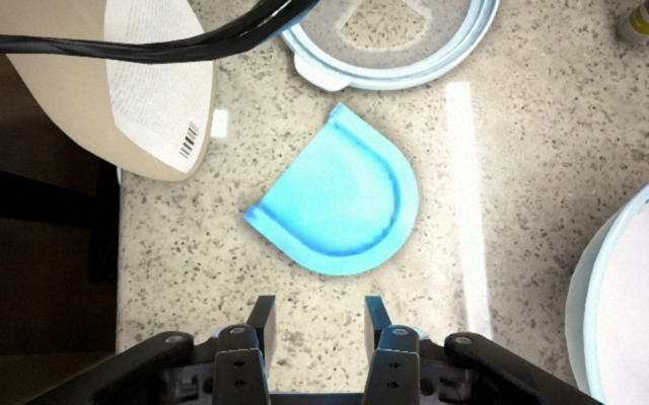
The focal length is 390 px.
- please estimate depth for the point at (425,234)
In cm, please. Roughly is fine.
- 30 centimeters.
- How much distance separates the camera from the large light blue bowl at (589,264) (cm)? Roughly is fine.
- 21 centimeters.
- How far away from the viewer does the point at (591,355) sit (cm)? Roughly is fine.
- 19 centimeters.
